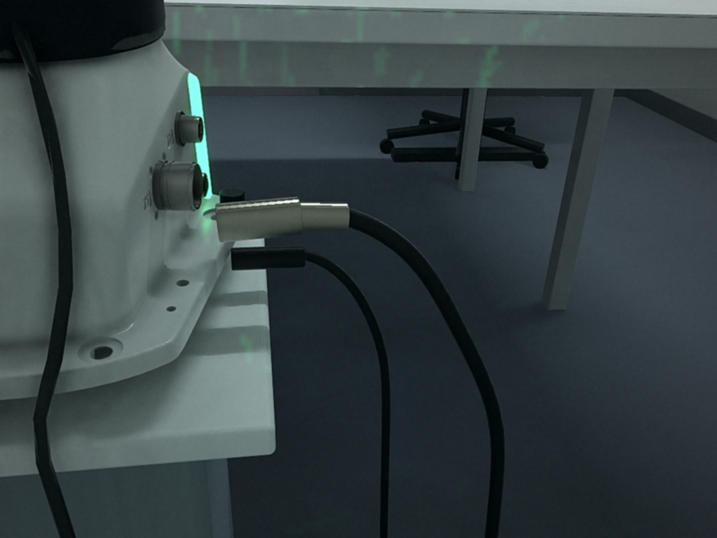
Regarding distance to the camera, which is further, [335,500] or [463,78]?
[335,500]

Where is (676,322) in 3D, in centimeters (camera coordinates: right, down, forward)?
(74.9, 12.6, 151.8)

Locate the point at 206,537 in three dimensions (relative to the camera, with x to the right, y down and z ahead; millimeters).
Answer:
(-83, 146, 351)

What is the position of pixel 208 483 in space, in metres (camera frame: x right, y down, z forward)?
(-0.079, 0.113, 0.340)

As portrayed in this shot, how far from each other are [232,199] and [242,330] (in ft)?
0.29

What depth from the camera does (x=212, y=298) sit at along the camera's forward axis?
34.5 centimetres

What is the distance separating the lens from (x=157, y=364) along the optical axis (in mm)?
257

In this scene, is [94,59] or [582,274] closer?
[94,59]

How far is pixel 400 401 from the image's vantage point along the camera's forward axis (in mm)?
1232

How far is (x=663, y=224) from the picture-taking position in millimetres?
2023

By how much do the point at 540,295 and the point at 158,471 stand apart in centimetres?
140.0

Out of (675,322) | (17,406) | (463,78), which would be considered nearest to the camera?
(17,406)

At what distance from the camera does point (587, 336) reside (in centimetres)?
145.2

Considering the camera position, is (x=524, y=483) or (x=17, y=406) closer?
(x=17, y=406)

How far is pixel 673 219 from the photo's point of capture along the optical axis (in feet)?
6.76

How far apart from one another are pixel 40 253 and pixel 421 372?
112.3 centimetres

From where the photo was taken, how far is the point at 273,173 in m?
2.30

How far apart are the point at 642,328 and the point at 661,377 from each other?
186 mm

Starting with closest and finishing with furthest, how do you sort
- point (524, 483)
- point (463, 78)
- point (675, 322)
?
point (463, 78) → point (524, 483) → point (675, 322)

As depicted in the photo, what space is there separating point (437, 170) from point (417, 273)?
208.9cm

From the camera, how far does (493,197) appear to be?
2167mm

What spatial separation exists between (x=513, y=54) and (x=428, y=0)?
8.5 cm

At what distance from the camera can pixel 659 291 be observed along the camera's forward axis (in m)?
1.65
